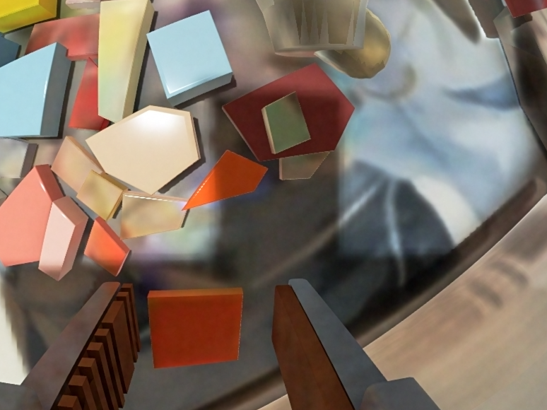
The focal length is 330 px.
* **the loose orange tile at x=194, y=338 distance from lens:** 7.3 cm
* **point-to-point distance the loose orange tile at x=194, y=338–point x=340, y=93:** 6.6 cm
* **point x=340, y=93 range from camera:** 6.9 cm
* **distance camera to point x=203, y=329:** 7.3 cm
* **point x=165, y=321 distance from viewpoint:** 7.1 cm
